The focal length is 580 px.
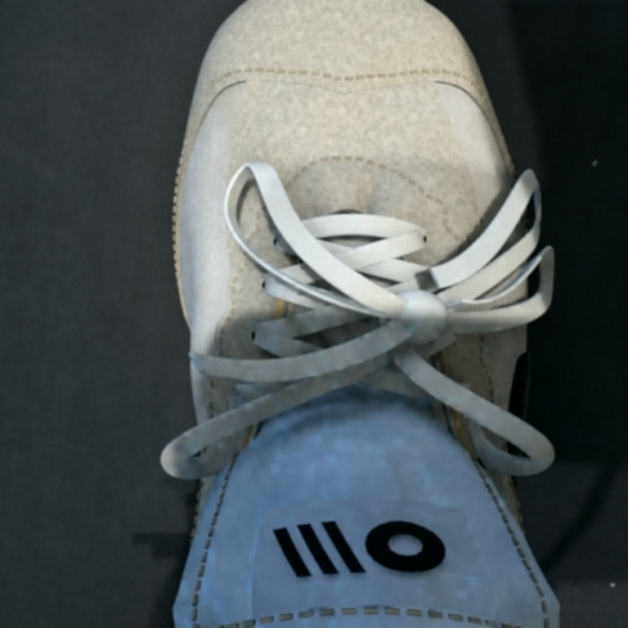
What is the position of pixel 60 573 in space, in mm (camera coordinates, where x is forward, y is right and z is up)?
(244, -107, -110)

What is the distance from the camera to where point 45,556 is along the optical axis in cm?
24.3

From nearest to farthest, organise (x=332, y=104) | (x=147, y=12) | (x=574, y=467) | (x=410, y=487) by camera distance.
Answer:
1. (x=410, y=487)
2. (x=332, y=104)
3. (x=147, y=12)
4. (x=574, y=467)

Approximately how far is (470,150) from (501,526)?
105mm

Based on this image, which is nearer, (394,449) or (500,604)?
(500,604)

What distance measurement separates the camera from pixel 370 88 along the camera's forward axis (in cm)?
16.3

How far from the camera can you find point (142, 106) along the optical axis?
222 millimetres

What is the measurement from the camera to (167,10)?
218mm

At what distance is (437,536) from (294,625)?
0.096 feet

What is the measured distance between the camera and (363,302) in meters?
0.129

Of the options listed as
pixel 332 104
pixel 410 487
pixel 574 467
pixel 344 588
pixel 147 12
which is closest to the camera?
pixel 344 588

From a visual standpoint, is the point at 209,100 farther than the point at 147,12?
No

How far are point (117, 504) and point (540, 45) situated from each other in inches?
9.74

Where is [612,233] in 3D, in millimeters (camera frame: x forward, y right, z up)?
(227, 117, 32)

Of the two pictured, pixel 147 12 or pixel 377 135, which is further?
pixel 147 12

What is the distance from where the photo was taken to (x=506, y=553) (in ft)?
0.353

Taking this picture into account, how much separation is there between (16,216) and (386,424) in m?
0.175

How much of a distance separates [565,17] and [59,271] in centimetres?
21.8

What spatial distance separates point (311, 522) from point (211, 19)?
191 mm

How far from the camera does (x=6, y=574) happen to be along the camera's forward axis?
0.800 ft

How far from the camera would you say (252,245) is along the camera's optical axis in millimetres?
163

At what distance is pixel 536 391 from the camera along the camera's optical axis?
0.769 ft

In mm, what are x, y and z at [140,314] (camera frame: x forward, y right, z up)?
(231, -69, 0)
